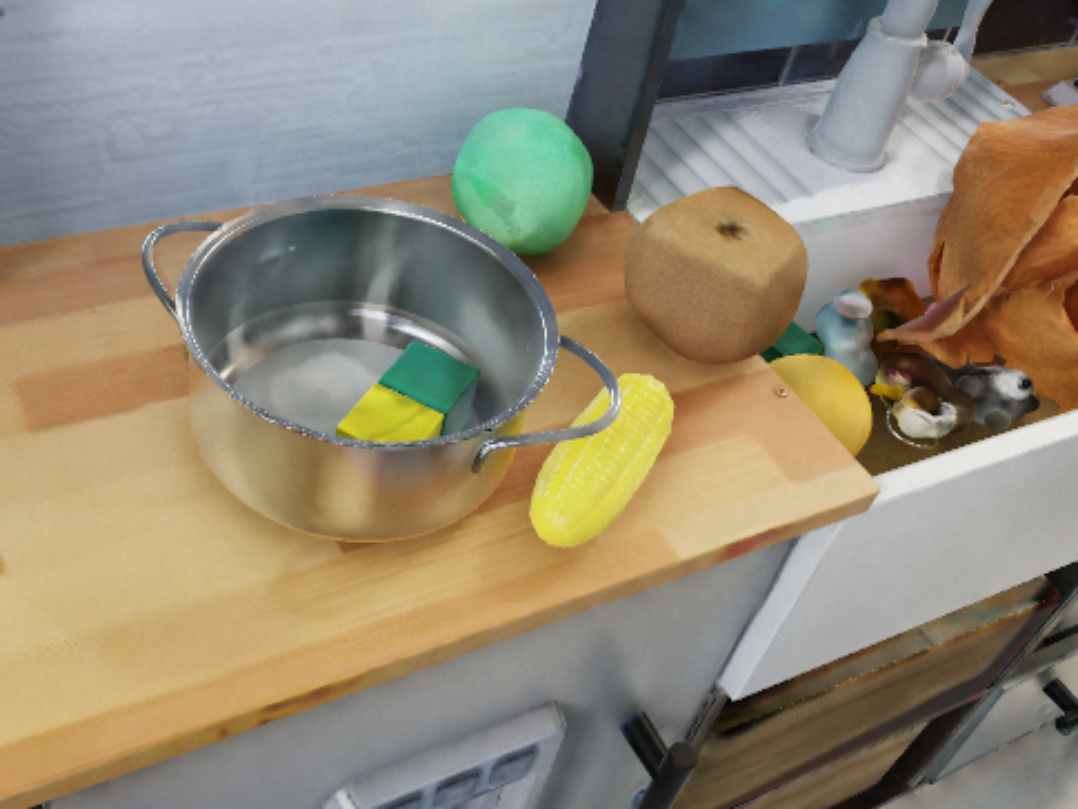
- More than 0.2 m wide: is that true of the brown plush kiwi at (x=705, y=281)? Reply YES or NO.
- NO
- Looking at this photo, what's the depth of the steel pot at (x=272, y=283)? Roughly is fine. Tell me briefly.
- About 0.49 m.
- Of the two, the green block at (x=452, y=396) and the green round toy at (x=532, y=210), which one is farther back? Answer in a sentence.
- It would be the green round toy.
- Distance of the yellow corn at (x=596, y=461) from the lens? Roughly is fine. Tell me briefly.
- Depth: 0.44 m.
